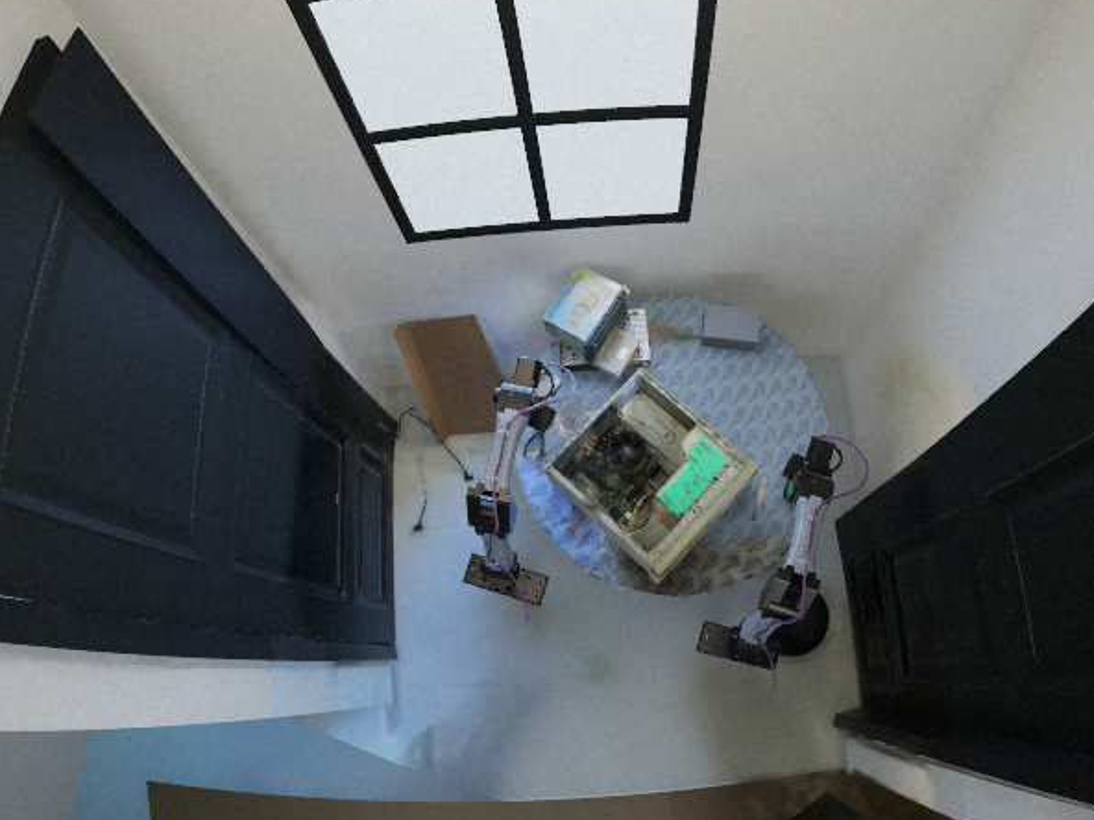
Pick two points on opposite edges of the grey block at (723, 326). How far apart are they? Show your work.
Real span ~ 15.7 cm
Endpoints: (702, 324), (759, 331)
Span in pixels = sqrt((759 - 702)**2 + (331 - 324)**2) = 57 px
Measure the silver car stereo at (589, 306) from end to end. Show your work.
Real span ~ 20.8 cm
Endpoints: (565, 343), (608, 279)
Span in pixels = sqrt((608 - 565)**2 + (343 - 279)**2) = 77 px
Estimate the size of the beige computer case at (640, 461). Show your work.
Real span ~ 39.2 cm
Endpoints: (593, 416), (709, 526)
Span in pixels = sqrt((709 - 593)**2 + (526 - 416)**2) = 160 px
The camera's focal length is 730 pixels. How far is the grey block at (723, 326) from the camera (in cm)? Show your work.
Depth = focal length * real span / span in pixels = 730 * 15.7 / 57 = 201.1 cm
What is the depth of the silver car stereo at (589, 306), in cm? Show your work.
Depth = focal length * real span / span in pixels = 730 * 20.8 / 77 = 197.2 cm
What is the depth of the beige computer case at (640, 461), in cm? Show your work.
Depth = focal length * real span / span in pixels = 730 * 39.2 / 160 = 178.9 cm
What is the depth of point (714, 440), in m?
1.760
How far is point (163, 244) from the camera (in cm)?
119.2
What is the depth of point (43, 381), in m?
0.905
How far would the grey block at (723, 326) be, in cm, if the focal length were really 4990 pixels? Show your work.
Depth = focal length * real span / span in pixels = 4990 * 15.7 / 57 = 1374.4 cm
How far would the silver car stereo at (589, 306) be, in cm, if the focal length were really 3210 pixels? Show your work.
Depth = focal length * real span / span in pixels = 3210 * 20.8 / 77 = 867.1 cm
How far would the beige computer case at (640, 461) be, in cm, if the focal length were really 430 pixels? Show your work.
Depth = focal length * real span / span in pixels = 430 * 39.2 / 160 = 105.3 cm
